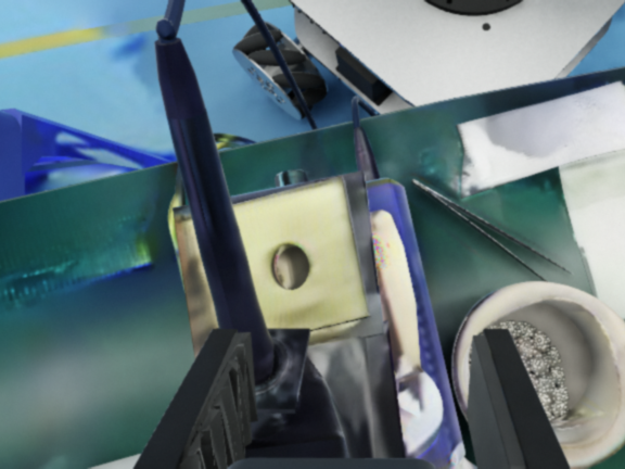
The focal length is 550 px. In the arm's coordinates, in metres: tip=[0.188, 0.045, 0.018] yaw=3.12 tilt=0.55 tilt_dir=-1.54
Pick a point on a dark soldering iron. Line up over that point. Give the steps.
Dark soldering iron: at (229, 258)
Spot straight below the gripper: (375, 352)
Error right in the image ≈ -0.044 m
Error up in the image ≈ 0.034 m
Image right, in the arm's axes = (cos(yaw), sin(yaw)) = (cos(3.12), sin(3.12)) = (-1.000, 0.022)
Image up, in the arm's axes = (-sin(yaw), cos(yaw)) = (-0.022, -1.000)
Move = error right × image right + error up × image up = -0.044 × (-1.000, 0.022) + 0.034 × (-0.022, -1.000) = (0.043, -0.035) m
New position = tip + move = (0.188, 0.045) + (0.043, -0.035) = (0.231, 0.010) m
Length of the move = √(0.043² + (-0.035)²) = 0.055 m
Lined up already (within 0.02 m)? 0.055 ≥ 0.02, so no
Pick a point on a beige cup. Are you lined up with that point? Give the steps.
Beige cup: at (610, 418)
Spot straight below the gripper: (375, 352)
Error right in the image ≈ 0.126 m
Error up in the image ≈ -0.037 m
Image right, in the arm's axes = (cos(yaw), sin(yaw)) = (cos(3.12), sin(3.12)) = (-1.000, 0.022)
Image up, in the arm's axes = (-sin(yaw), cos(yaw)) = (-0.022, -1.000)
Move = error right × image right + error up × image up = 0.126 × (-1.000, 0.022) + (-0.037) × (-0.022, -1.000) = (-0.125, 0.040) m
New position = tip + move = (0.188, 0.045) + (-0.125, 0.040) = (0.063, 0.085) m
Length of the move = √((-0.125)² + 0.040²) = 0.131 m
Lined up (within 0.02 m)? 0.131 ≥ 0.02, so no
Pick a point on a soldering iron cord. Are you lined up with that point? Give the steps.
Soldering iron cord: at (250, 4)
Spot straight below the gripper: (375, 352)
Error right in the image ≈ -0.056 m
Error up in the image ≈ 0.154 m
Image right, in the arm's axes = (cos(yaw), sin(yaw)) = (cos(3.12), sin(3.12)) = (-1.000, 0.022)
Image up, in the arm's axes = (-sin(yaw), cos(yaw)) = (-0.022, -1.000)
Move = error right × image right + error up × image up = -0.056 × (-1.000, 0.022) + 0.154 × (-0.022, -1.000) = (0.053, -0.155) m
New position = tip + move = (0.188, 0.045) + (0.053, -0.155) = (0.241, -0.110) m
Length of the move = √(0.053² + (-0.155)²) = 0.164 m
Lined up (within 0.02 m)? 0.164 ≥ 0.02, so no
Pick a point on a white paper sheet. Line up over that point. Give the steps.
White paper sheet: at (575, 129)
Spot straight below the gripper: (375, 352)
Error right in the image ≈ 0.130 m
Error up in the image ≈ 0.143 m
Image right, in the arm's axes = (cos(yaw), sin(yaw)) = (cos(3.12), sin(3.12)) = (-1.000, 0.022)
Image up, in the arm's axes = (-sin(yaw), cos(yaw)) = (-0.022, -1.000)
Move = error right × image right + error up × image up = 0.130 × (-1.000, 0.022) + 0.143 × (-0.022, -1.000) = (-0.133, -0.140) m
New position = tip + move = (0.188, 0.045) + (-0.133, -0.140) = (0.055, -0.095) m
Length of the move = √((-0.133)² + (-0.140)²) = 0.193 m
Lined up already (within 0.02 m)? 0.193 ≥ 0.02, so no
